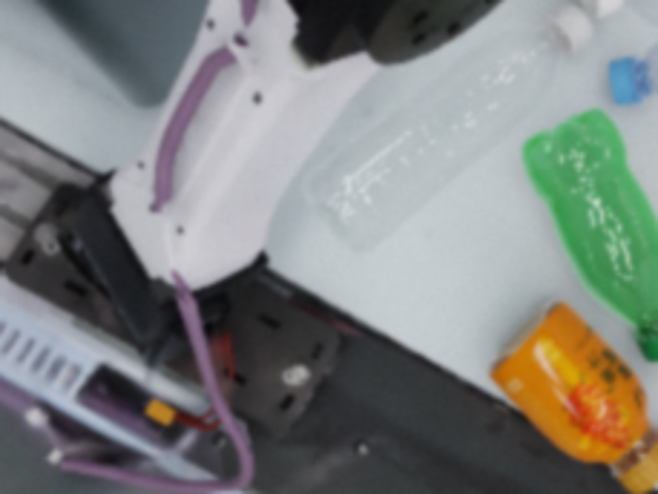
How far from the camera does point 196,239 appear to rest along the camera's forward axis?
1.468 ft

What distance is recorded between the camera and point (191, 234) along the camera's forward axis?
0.44m

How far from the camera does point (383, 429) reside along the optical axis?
24.70 inches

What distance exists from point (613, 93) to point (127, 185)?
0.33 m

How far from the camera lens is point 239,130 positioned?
381 millimetres

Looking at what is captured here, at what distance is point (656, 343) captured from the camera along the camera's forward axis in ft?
1.96

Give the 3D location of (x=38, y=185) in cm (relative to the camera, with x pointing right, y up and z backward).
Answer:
(-18.0, 4.0, -67.1)

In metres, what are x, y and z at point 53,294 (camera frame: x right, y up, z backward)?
(-0.162, -0.028, -0.638)

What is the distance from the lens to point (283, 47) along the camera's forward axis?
0.34 metres

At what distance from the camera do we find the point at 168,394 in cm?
64.0

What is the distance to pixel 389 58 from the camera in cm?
31.8

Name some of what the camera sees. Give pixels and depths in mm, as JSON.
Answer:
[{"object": "orange plastic bottle", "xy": [587, 392], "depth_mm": 560}]
